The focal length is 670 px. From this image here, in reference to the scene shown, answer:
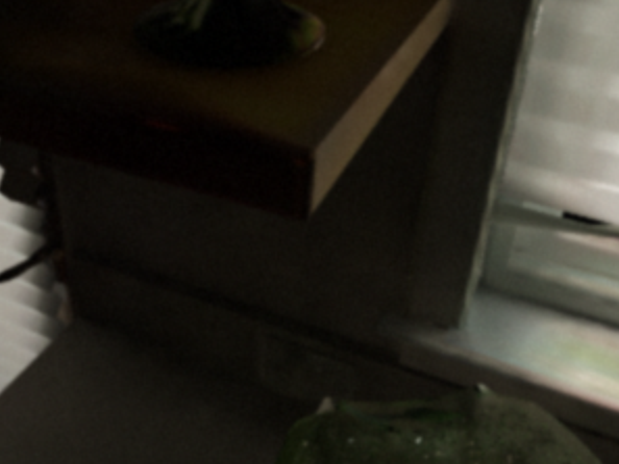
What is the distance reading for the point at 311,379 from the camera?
80.4 centimetres

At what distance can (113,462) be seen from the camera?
76.3 cm

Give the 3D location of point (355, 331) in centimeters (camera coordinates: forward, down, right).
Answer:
(77.1, 10.7, 5.1)

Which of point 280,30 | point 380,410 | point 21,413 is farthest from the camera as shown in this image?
point 21,413

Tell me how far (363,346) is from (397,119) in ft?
0.925

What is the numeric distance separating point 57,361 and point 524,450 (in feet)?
1.926

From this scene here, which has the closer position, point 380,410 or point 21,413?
point 380,410

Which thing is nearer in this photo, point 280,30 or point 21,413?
point 280,30

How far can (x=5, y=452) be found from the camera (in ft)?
2.510

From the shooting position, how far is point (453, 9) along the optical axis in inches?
20.79

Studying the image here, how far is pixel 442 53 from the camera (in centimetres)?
55.2

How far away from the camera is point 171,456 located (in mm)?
773

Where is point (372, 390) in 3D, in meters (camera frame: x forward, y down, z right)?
(0.783, 0.172, 0.070)

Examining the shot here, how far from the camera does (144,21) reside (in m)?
0.369

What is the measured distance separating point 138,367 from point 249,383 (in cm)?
14.0

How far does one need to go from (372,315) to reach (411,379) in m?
0.079

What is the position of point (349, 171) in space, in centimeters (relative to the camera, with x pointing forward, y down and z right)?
(65.6, -6.1, 3.9)

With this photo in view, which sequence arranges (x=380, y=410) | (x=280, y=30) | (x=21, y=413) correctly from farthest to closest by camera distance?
1. (x=21, y=413)
2. (x=380, y=410)
3. (x=280, y=30)

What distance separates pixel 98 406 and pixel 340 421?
40.1 centimetres

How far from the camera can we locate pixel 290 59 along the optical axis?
0.349m

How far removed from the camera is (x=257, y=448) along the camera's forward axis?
2.584ft

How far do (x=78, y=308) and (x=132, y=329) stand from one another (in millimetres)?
85
